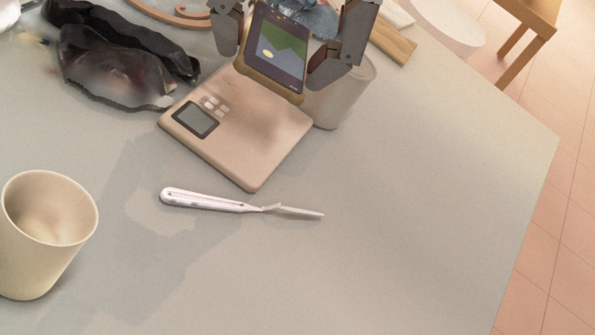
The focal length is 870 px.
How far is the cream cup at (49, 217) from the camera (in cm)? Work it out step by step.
Physical size ≈ 9.0 cm
Opposite edges: (49, 170), (49, 289)
Apparent size = 289 - 170 = 119 px
Depth = focal length * physical size / apparent size = 870 * 9.0 / 119 = 65.8 cm
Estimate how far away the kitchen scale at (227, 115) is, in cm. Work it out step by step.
Physical size ≈ 12.4 cm
Opposite edges: (193, 89), (284, 158)
Apparent size = sqrt((284 - 193)^2 + (158 - 89)^2) = 114 px
Depth = focal length * physical size / apparent size = 870 * 12.4 / 114 = 94.6 cm
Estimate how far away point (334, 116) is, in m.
1.029
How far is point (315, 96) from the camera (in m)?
1.016
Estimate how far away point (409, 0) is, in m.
2.593
